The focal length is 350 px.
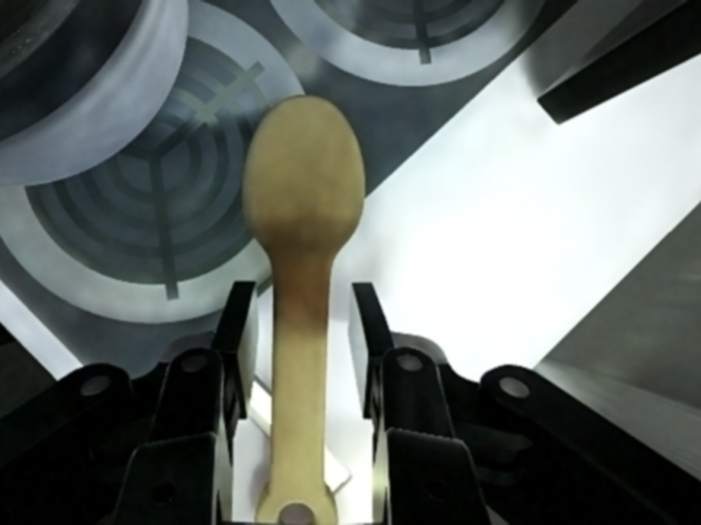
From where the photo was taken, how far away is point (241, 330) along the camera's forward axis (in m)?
0.085

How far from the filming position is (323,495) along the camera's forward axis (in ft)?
0.379

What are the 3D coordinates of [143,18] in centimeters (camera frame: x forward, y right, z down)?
(7.8, -5.1, -5.9)

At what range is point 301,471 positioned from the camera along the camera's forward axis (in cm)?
11.4

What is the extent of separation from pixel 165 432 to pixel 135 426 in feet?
0.050

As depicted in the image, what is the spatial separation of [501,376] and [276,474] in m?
0.082

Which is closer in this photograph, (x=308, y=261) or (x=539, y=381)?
(x=539, y=381)

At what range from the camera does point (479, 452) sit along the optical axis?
75 millimetres

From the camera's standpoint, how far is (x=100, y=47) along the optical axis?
6.9 cm

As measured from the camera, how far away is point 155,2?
81 millimetres

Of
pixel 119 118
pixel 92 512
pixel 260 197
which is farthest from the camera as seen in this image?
pixel 260 197

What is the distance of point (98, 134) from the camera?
0.090 metres

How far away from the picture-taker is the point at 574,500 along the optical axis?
68mm

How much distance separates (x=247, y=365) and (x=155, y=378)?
0.077ft

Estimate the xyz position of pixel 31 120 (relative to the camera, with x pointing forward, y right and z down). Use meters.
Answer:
(0.068, -0.071, -0.032)

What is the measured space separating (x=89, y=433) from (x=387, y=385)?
0.056 meters

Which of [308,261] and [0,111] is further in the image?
[308,261]

